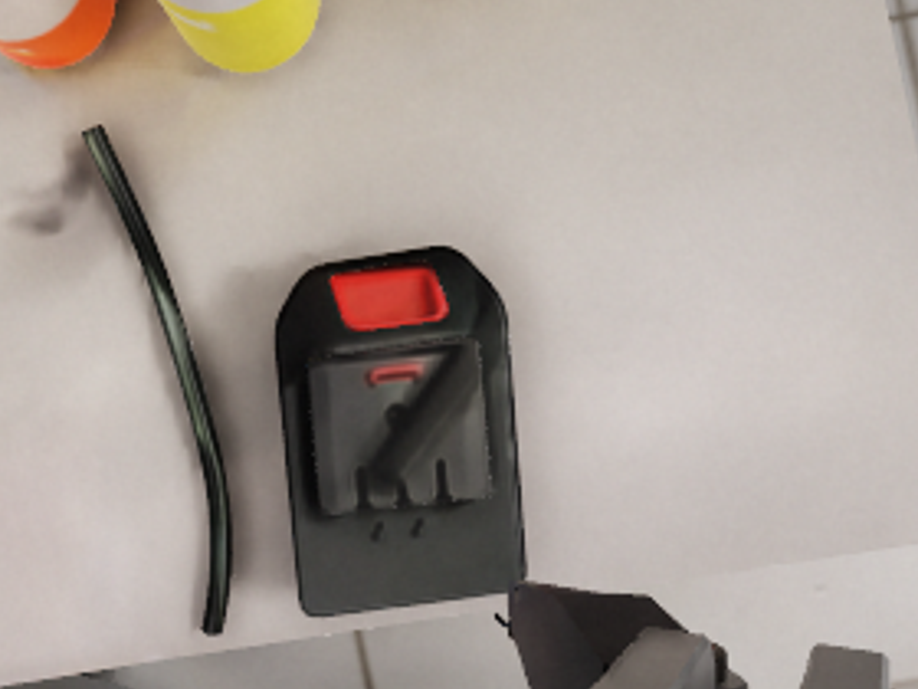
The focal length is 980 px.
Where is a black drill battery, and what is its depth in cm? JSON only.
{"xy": [421, 346], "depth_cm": 29.5}
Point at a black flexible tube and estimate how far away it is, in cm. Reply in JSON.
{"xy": [155, 267], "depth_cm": 33.4}
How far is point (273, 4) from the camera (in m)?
0.281
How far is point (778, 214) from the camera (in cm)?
33.0
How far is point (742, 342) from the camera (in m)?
0.330
